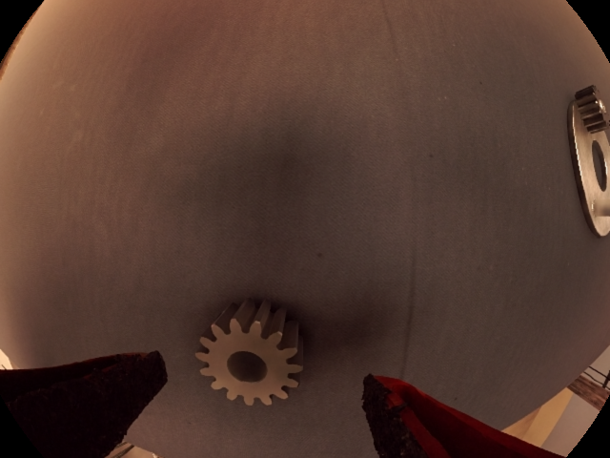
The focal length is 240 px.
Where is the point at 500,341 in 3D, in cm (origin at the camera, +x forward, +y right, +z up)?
(10.5, 12.6, -7.2)

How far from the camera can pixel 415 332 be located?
0.342ft

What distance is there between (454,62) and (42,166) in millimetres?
298

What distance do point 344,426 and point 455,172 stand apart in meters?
0.154

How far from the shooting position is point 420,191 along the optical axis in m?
0.102

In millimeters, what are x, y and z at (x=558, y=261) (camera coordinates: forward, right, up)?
(104, 187, -24)

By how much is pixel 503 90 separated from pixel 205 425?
290 mm

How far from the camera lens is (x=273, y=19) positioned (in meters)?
0.098

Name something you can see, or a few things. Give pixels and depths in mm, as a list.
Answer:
- silver gear [254, 357]: 98 mm

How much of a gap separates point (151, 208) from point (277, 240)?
66 mm

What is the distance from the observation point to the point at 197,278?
10.3cm

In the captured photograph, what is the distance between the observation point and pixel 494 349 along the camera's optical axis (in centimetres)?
10.6

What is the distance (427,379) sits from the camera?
10.6cm

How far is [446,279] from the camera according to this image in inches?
4.07

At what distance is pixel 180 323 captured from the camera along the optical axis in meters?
0.103
